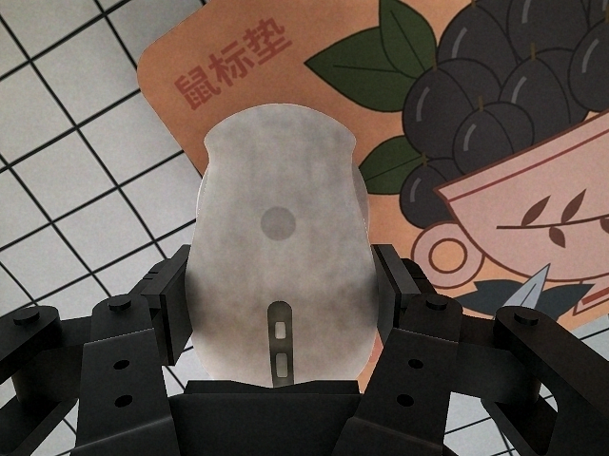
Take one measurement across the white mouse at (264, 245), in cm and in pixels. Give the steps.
True size ≈ 5.0 cm
Edge pixels: (189, 253), (368, 236)
Size in pixels = sqrt((368 - 189)^2 + (253 - 236)^2) = 180 px
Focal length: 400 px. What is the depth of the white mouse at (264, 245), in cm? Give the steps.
Depth = focal length * true size / size in pixels = 400 * 5.0 / 180 = 11.1 cm
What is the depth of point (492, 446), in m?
0.306
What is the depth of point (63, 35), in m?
0.205
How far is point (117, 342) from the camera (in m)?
0.073
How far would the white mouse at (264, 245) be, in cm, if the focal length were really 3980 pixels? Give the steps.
Depth = focal length * true size / size in pixels = 3980 * 5.0 / 180 = 110.6 cm
